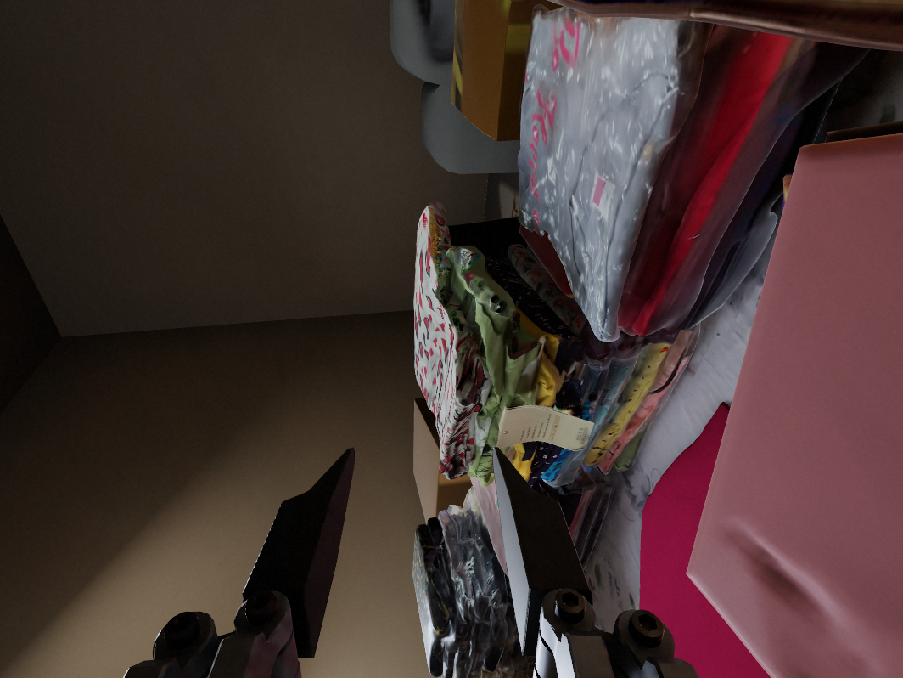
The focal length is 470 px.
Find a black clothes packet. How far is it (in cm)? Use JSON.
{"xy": [457, 634], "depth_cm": 85.6}
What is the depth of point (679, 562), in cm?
55.4
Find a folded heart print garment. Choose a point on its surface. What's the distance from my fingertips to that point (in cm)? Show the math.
Where the fingertips would meet: at (423, 453), depth ≈ 15.3 cm
Folded heart print garment: at (432, 274), depth ≈ 60.9 cm
Ahead = object depth - fingertip depth = 60.9 - 15.3 = 45.6 cm
Right of the fingertips ≈ 0.1 cm
Down from the fingertips ≈ -12.1 cm
Straight-line distance = √(ahead² + right² + down²) = √(45.6² + 0.1² + (-12.1)²) = 47.2 cm
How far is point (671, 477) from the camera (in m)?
0.554
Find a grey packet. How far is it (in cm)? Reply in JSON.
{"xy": [645, 83], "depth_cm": 30.2}
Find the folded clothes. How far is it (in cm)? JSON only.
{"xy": [490, 330], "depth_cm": 47.0}
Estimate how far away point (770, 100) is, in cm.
26.9
